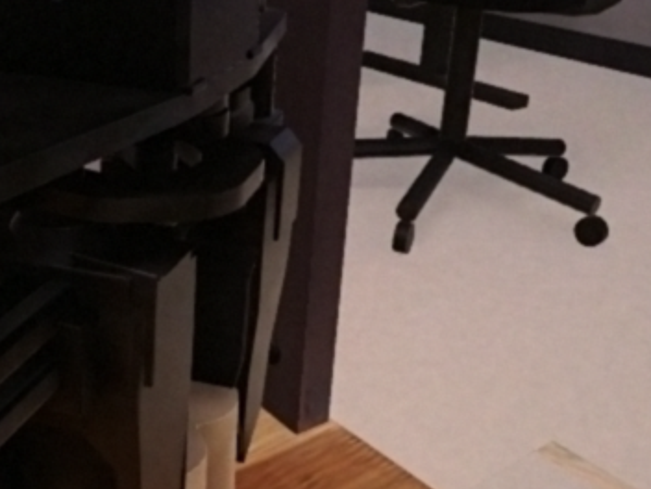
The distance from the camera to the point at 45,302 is 9.2 centimetres.
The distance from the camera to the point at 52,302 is 9.3 centimetres.
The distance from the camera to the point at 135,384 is 10.0 centimetres.
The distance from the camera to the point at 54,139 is 8.4 centimetres.
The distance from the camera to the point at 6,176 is 7.7 centimetres.
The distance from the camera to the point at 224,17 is 11.2 centimetres.
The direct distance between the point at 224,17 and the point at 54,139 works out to 3.5 centimetres.
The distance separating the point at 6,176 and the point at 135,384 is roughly 3.1 centimetres.
